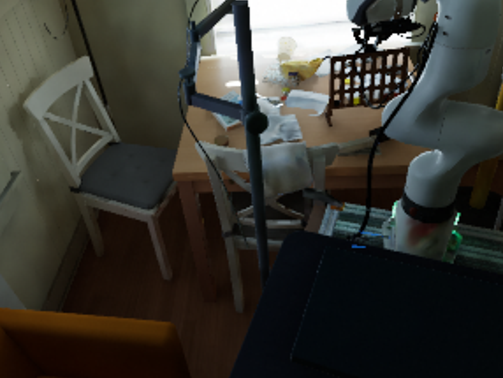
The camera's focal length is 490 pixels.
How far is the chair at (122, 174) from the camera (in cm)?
219.2
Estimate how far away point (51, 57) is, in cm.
225.6
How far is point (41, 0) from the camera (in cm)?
217.3
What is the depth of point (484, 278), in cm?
94.1
